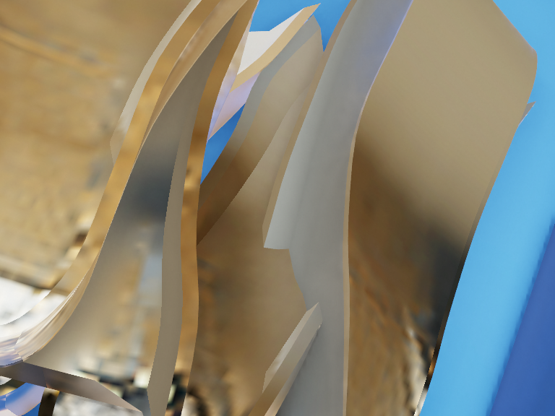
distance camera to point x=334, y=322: 0.411 meters
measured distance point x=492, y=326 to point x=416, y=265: 0.077 meters
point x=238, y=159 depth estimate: 0.463 meters
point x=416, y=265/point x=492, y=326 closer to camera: Point x=416, y=265
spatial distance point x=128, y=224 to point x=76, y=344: 0.034 meters
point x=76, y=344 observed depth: 0.407 meters
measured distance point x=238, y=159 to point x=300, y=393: 0.078 meters
